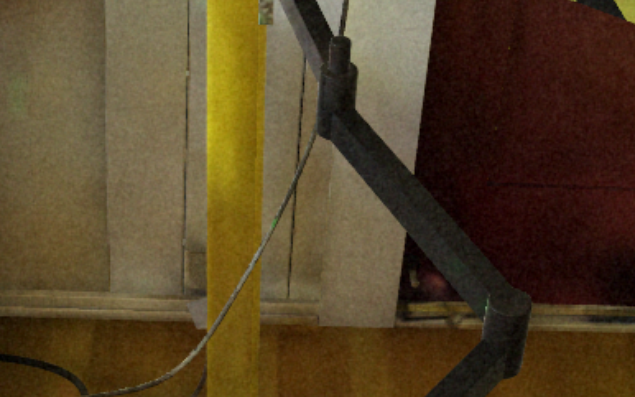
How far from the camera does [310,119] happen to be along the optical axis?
221.5 centimetres

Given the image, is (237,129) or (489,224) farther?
(489,224)

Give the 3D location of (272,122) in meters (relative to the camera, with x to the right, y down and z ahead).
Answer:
(-0.065, -0.109, 2.217)

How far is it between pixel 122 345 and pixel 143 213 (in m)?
0.214

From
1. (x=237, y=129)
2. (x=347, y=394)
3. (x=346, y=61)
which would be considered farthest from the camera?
(x=347, y=394)

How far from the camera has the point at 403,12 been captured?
208.9 cm

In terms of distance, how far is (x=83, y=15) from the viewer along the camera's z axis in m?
2.106

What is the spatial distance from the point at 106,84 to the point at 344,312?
21.04 inches

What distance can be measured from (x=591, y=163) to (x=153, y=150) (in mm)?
649

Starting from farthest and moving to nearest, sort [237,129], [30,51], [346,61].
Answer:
[30,51] → [237,129] → [346,61]

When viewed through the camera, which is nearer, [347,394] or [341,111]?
[341,111]

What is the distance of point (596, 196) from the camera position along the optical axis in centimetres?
232.4

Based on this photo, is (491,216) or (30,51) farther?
(491,216)

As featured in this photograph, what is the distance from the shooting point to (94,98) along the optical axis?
2188mm

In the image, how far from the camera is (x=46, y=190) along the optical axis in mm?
2284

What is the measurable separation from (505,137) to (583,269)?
283 mm

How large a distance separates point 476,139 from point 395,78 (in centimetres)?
17.8

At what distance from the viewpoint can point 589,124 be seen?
225.4cm

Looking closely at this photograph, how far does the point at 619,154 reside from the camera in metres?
2.288

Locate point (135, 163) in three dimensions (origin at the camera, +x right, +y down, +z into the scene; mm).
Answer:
(-265, -50, 2255)

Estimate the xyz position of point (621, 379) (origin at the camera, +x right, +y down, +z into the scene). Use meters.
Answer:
(0.466, 0.278, 2.367)

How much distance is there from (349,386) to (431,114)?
43.1 centimetres

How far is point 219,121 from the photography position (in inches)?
66.09
